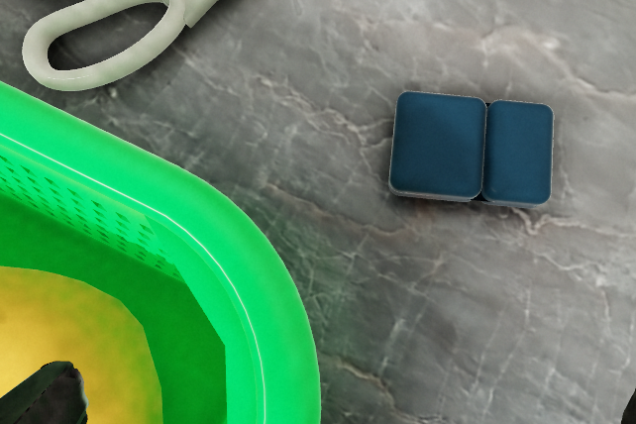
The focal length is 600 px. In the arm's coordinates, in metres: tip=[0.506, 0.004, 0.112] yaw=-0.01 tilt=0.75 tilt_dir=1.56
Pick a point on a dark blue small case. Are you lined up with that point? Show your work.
Dark blue small case: pixel (441, 132)
Where the gripper would land if lowered vertically: (359, 334)
Error right in the image: about 0.028 m
Error up in the image: about 0.079 m
Image right, in the arm's axes = (cos(yaw), sin(yaw)) = (cos(-0.01), sin(-0.01)) = (1.000, -0.010)
Image up, in the arm's axes = (-sin(yaw), cos(yaw)) = (0.010, 1.000)
Move = error right * image right + error up * image up = 0.028 * (1.000, -0.010) + 0.079 * (0.010, 1.000) = (0.029, 0.079) m
Goal = tip + move = (0.506, 0.004) + (0.029, 0.079) = (0.535, 0.083) m
Distance to move = sqrt(0.029^2 + 0.079^2) = 0.084 m
Lined up (within 0.02 m)? 0.084 >= 0.02, so no
